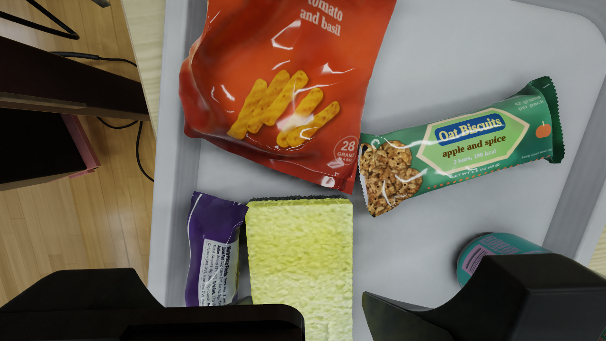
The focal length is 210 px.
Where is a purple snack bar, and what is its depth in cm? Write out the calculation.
Pixel: (220, 242)
Edges: (189, 248), (238, 254)
Size in pixels = √((238 - 189)² + (254 - 248)²) = 49 px
True size ≈ 3.3 cm
Depth = focal length · true size / size in pixels = 210 · 3.3 / 49 = 14.1 cm
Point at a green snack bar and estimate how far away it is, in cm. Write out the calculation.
Pixel: (415, 167)
Edges: (359, 176), (559, 117)
Size in pixels = √((559 - 359)² + (176 - 117)²) = 209 px
True size ≈ 12.9 cm
Depth = focal length · true size / size in pixels = 210 · 12.9 / 209 = 13.0 cm
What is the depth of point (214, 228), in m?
0.13
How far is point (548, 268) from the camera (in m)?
0.05
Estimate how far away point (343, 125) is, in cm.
11.5
